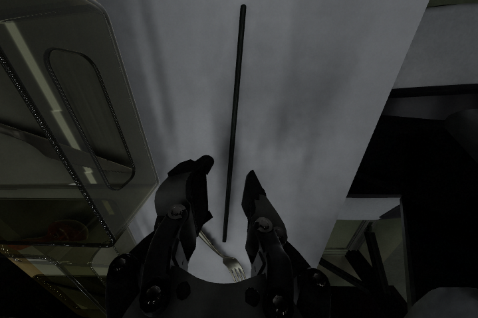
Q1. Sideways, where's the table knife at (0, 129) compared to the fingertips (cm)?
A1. 21.9 centimeters left.

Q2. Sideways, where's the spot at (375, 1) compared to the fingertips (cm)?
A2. 8.5 centimeters right.

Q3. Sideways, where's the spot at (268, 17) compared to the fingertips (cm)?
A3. 2.2 centimeters right.

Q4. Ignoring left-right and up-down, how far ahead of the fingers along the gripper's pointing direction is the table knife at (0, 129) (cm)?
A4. 2.6 centimeters.

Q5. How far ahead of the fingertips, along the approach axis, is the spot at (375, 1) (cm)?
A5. 5.0 centimeters.

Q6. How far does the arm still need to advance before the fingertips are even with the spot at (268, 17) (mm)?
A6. 50 millimeters.

